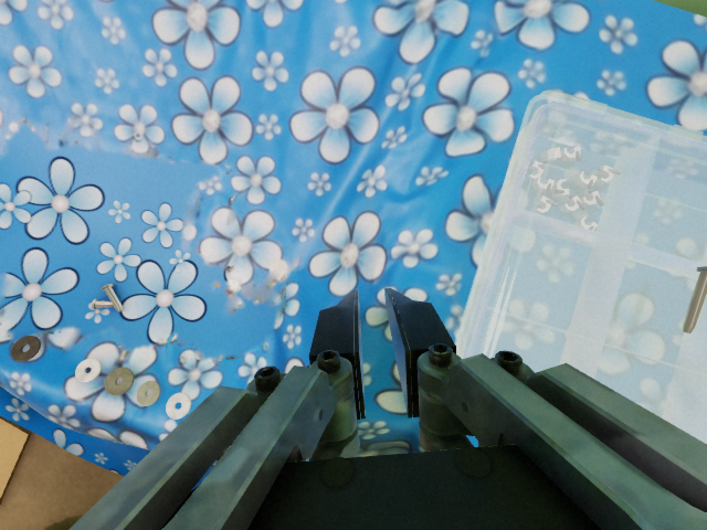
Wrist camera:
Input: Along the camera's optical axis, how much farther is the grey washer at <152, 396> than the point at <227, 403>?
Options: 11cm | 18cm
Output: 18cm
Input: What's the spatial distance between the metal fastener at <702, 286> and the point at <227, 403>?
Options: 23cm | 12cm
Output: 23cm
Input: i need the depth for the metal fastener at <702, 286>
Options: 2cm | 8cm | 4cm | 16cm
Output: 16cm
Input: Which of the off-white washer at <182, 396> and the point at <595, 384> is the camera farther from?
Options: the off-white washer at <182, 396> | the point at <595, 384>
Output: the off-white washer at <182, 396>
